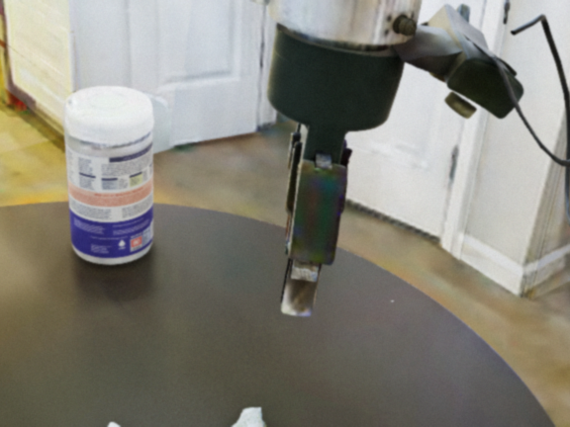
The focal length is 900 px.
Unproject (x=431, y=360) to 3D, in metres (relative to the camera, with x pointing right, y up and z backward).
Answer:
(0.173, -0.173, -1.053)

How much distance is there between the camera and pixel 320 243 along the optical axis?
20.11 inches

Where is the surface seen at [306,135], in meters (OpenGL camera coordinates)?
(0.013, 0.046, -0.532)

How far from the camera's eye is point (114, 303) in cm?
110.8

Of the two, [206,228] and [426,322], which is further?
[206,228]

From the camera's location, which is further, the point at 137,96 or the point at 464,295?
the point at 464,295

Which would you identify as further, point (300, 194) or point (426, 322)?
point (426, 322)

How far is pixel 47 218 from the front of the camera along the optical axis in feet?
4.151

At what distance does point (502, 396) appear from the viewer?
39.60 inches

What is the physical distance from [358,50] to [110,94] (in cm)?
67.0

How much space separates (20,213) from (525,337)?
1474mm

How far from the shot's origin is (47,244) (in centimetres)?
121.0

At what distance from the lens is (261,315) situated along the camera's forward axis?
110.6 centimetres

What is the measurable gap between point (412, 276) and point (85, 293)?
4.990ft

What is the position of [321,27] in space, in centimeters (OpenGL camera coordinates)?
(2.0, 10.2, -49.2)

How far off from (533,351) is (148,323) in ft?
4.730

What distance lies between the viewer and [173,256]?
1205mm

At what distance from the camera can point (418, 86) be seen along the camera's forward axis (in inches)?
98.58

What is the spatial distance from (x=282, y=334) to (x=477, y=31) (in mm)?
566

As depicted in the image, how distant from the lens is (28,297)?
111.0cm

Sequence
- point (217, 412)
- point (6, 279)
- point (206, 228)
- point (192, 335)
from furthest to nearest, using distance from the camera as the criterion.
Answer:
point (206, 228)
point (6, 279)
point (192, 335)
point (217, 412)

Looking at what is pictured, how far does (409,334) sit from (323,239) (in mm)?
611

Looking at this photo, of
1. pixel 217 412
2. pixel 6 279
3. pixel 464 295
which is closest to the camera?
pixel 217 412
